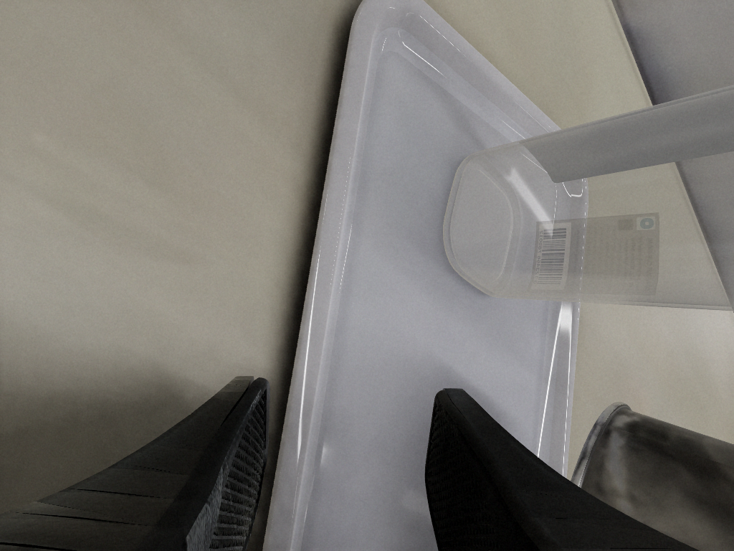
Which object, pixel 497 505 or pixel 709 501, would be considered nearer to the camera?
pixel 497 505

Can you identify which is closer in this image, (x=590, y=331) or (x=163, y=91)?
(x=163, y=91)

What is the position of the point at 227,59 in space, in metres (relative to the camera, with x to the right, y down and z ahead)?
(-0.041, -0.064, 0.156)

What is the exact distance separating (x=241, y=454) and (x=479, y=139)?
7.66 inches

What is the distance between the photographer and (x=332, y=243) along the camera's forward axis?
0.549 ft

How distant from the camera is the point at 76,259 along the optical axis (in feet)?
0.41

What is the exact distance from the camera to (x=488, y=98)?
0.24m

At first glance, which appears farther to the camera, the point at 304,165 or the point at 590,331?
the point at 590,331

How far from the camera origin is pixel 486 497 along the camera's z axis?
3.10 inches

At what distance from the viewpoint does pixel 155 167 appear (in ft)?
0.46

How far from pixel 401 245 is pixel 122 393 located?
113 millimetres

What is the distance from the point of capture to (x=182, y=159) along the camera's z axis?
14.6 centimetres

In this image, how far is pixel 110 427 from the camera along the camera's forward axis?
13.1cm

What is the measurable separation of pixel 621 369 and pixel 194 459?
1.195 ft

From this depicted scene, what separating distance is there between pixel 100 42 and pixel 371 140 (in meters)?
0.09

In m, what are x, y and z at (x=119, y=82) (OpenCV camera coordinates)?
(-0.063, -0.049, 0.134)

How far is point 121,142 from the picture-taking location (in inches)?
5.29

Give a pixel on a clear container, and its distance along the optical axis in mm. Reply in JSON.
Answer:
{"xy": [621, 177], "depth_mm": 170}
